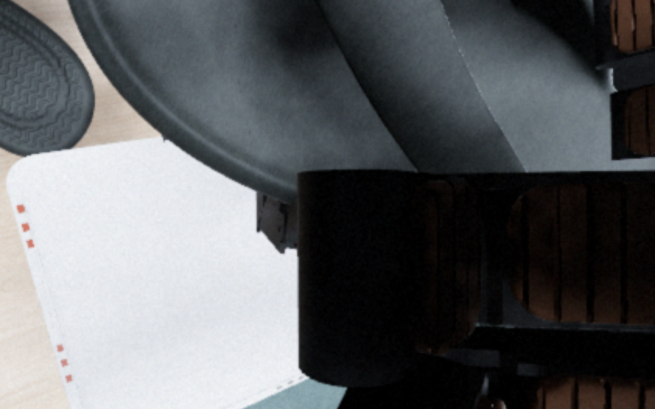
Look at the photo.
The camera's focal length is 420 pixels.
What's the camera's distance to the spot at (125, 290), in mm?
341
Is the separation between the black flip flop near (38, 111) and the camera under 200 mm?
No
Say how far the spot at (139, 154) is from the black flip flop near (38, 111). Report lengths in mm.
127
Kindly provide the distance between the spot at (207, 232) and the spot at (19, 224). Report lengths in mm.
135
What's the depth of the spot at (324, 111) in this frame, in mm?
152
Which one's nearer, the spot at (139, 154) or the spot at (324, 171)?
spot at (324, 171)
